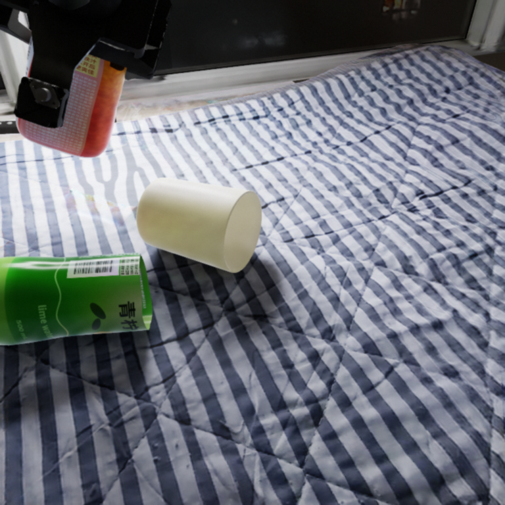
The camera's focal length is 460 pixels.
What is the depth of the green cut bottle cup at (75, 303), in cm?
33.8
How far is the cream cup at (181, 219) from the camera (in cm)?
42.0
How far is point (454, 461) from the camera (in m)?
0.282
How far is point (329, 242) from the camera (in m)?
0.448
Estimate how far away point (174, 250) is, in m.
0.405
